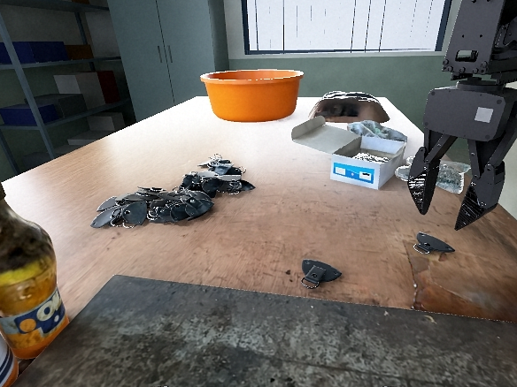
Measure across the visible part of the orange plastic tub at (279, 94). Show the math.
True size ≈ 32.8 cm
Edge pixels: (208, 96), (297, 96)
Size in the image = 297 - 208 = 89 px
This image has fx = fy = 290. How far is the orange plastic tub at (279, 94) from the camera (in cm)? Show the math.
Distance from the camera = focal length * true size / size in the image = 290 * 32.8 / 89 = 106.9 cm
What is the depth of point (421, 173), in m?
0.384
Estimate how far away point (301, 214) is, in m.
0.490
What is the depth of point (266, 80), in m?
0.952
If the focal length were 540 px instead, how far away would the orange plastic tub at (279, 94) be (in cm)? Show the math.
Distance from the camera = focal length * true size / size in the image = 540 * 32.8 / 89 = 199.0 cm
